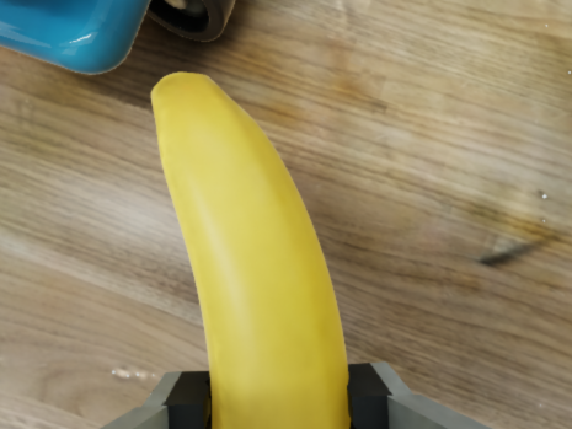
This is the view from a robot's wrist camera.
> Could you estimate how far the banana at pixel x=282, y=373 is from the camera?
Its depth is about 5.5 cm.
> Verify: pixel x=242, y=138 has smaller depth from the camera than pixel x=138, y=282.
Yep.
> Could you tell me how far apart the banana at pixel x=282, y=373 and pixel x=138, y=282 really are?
Straight line: 13.8 cm.
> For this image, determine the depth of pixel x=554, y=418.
Around 17.1 cm.
